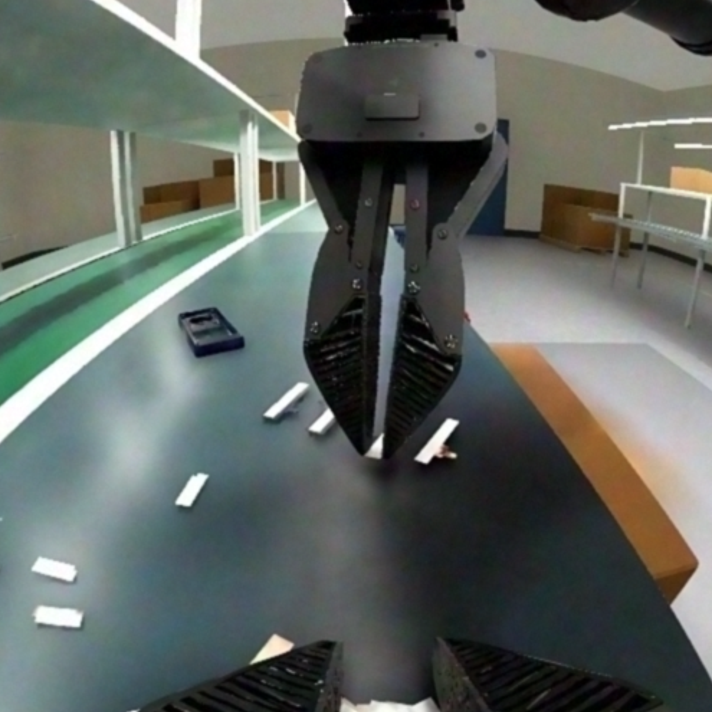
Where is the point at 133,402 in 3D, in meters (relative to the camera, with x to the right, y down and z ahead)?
(-0.150, 0.031, 0.258)

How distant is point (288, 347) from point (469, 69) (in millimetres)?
255

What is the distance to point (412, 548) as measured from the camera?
153 mm

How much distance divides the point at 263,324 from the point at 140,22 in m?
0.379

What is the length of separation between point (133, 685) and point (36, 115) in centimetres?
89.8

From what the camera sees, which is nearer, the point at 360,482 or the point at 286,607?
the point at 286,607

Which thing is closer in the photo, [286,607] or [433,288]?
[286,607]

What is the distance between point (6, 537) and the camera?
0.448 feet

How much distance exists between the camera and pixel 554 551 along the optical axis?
14.5cm

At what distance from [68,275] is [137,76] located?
0.434 m

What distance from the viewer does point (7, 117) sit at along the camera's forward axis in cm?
49.2

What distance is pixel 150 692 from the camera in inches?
3.55

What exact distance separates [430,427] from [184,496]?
136mm

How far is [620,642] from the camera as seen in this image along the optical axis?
0.331ft

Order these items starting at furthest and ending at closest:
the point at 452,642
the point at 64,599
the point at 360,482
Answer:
the point at 360,482 → the point at 64,599 → the point at 452,642

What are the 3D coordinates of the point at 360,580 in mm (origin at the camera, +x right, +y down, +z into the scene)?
(1, 82, 139)

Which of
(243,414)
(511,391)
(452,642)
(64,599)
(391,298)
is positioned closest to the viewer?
(452,642)

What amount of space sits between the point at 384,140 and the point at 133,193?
1170 millimetres

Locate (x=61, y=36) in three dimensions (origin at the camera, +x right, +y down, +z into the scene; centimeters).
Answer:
(-31.4, -33.8, 27.9)

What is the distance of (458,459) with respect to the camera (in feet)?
0.675

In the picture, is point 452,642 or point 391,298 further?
point 391,298

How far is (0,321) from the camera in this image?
0.457 meters

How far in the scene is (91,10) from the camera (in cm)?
24.8
